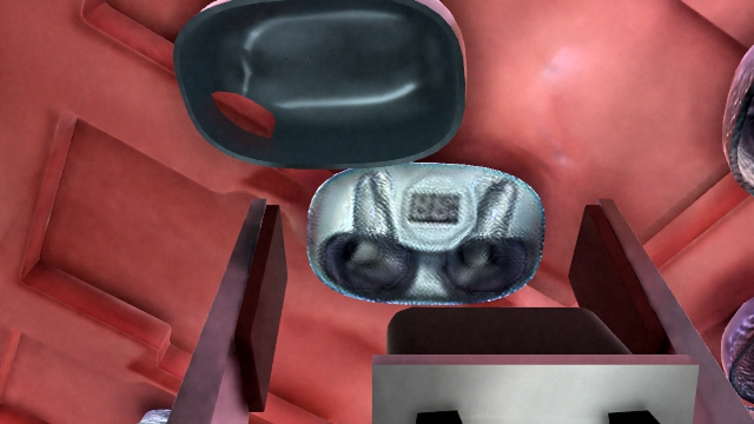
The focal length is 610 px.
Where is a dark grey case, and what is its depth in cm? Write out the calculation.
Location: (387, 81)
Endpoints: (178, 84), (466, 84)
Apparent size = 466 - 178 = 288 px
Physical size: about 6.4 cm
Depth = focal length * physical size / apparent size = 610 * 6.4 / 288 = 13.6 cm
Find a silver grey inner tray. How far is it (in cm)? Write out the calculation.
Location: (383, 226)
Endpoints: (306, 233), (543, 233)
Apparent size = 543 - 306 = 237 px
Physical size: about 6.0 cm
Depth = focal length * physical size / apparent size = 610 * 6.0 / 237 = 15.4 cm
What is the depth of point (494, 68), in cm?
14.3
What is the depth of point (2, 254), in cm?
19.5
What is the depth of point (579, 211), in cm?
16.1
